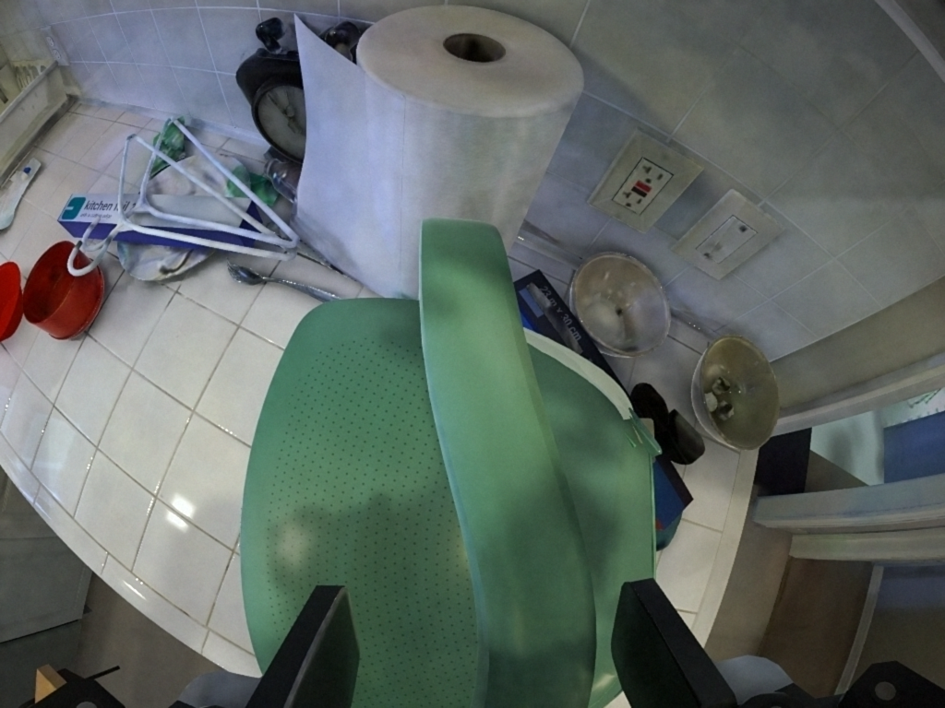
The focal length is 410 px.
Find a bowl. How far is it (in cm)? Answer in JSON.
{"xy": [625, 329], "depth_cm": 48.2}
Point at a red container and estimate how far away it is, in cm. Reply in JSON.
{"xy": [53, 299], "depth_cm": 35.4}
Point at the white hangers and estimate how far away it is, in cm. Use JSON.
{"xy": [122, 225], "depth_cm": 33.4}
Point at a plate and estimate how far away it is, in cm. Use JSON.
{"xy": [148, 255], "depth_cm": 40.5}
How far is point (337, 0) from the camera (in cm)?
26.8
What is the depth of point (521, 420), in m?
0.08
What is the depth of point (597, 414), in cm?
19.5
